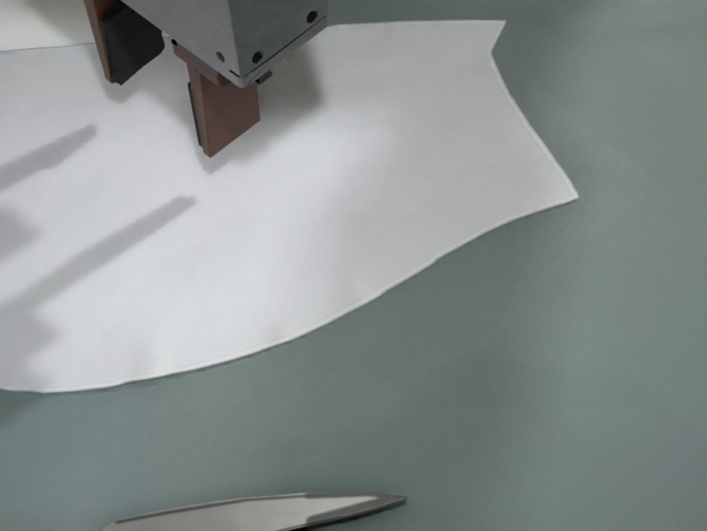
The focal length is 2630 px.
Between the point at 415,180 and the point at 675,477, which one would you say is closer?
the point at 675,477

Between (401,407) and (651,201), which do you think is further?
(651,201)

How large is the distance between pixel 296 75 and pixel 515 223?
121mm

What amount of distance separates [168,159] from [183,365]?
0.357 feet

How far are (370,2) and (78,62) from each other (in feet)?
0.411

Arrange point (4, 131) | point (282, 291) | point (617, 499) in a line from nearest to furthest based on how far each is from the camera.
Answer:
point (617, 499) < point (282, 291) < point (4, 131)

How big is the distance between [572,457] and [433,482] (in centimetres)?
5.1

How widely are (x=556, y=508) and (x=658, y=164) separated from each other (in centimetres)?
17.5

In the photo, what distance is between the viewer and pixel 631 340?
0.974 m

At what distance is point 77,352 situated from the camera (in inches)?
38.51

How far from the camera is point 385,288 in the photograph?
99.4 cm

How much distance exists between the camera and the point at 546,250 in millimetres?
1007

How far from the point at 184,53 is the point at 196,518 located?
17.1 centimetres

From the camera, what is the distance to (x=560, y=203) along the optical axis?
102.1 cm

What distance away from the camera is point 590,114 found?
1.057 metres

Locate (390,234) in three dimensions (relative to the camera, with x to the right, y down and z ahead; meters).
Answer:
(0.014, -0.012, 1.014)

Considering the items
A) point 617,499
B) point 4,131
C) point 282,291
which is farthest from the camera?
point 4,131

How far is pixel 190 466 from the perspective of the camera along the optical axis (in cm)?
94.1

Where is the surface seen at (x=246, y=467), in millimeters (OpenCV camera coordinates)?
(-38, 72, 940)

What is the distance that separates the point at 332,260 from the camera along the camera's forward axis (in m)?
1.006

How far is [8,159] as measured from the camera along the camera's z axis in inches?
41.29

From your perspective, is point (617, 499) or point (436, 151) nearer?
point (617, 499)

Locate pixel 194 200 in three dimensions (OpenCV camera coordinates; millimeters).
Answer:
(-62, -25, 1030)
